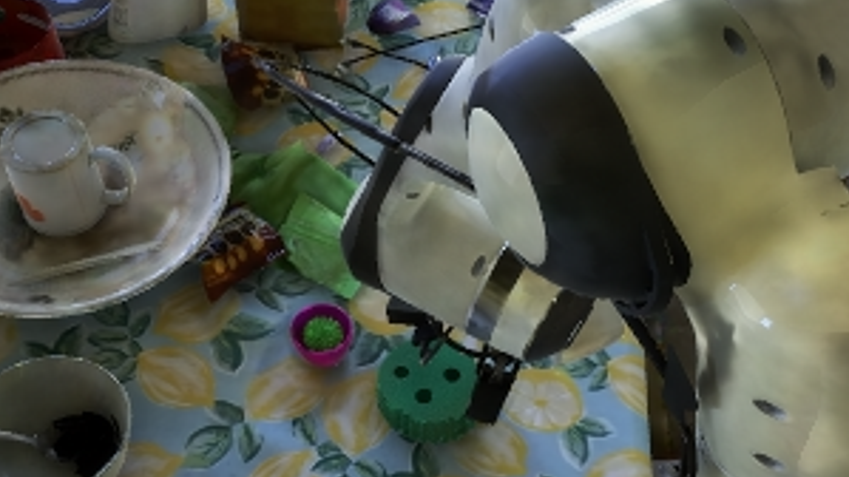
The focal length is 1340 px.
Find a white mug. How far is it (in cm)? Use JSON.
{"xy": [55, 205], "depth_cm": 131.0}
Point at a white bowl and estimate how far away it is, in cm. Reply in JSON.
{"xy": [1, 404], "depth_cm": 120.2}
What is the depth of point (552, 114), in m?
0.504
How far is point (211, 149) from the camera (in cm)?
136.2
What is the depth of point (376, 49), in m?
1.508
